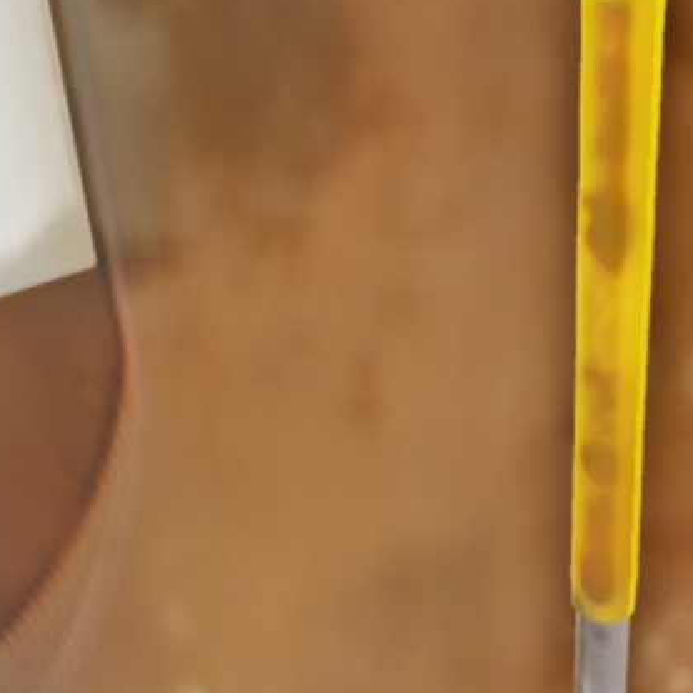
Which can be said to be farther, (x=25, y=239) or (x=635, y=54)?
(x=25, y=239)

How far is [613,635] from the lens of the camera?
0.117 meters

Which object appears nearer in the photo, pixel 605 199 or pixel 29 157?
pixel 605 199

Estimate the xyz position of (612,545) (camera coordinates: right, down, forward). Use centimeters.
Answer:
(3.7, 2.8, 11.1)

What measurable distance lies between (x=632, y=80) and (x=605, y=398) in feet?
0.131

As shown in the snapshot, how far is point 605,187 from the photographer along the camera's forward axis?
95mm

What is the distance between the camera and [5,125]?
0.112 metres

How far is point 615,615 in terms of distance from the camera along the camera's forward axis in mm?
115

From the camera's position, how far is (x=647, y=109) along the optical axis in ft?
0.301

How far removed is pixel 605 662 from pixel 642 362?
0.156ft

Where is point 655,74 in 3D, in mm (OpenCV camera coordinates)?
(36, -32, 91)

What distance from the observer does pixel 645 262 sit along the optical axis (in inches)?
3.87

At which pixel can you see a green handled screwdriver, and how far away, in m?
(620, 64), 0.090 m

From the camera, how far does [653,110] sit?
0.303 feet

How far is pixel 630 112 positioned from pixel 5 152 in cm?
7.8

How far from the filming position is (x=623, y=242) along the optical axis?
0.317 feet
